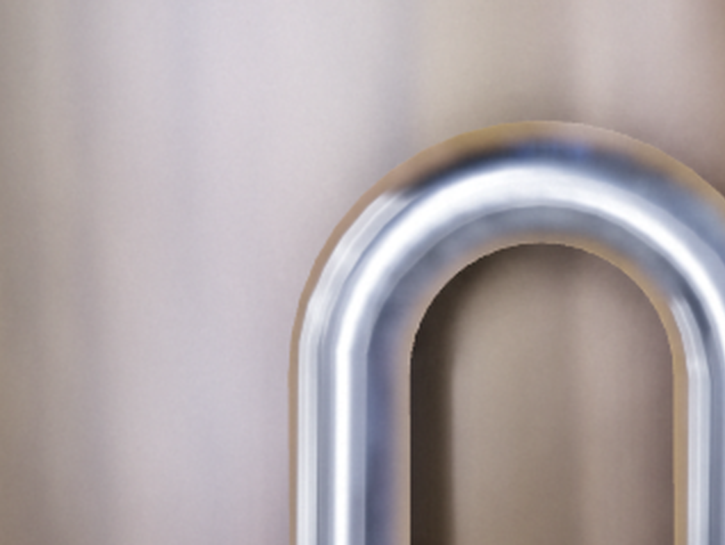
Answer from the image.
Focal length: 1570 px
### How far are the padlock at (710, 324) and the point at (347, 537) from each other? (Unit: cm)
2.7 centimetres

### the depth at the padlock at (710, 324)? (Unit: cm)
9.8 centimetres

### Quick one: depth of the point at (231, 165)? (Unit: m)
0.117 metres

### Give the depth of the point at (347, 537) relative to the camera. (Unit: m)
0.101 metres

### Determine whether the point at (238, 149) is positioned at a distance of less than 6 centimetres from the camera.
no

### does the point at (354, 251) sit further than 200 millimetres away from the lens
no

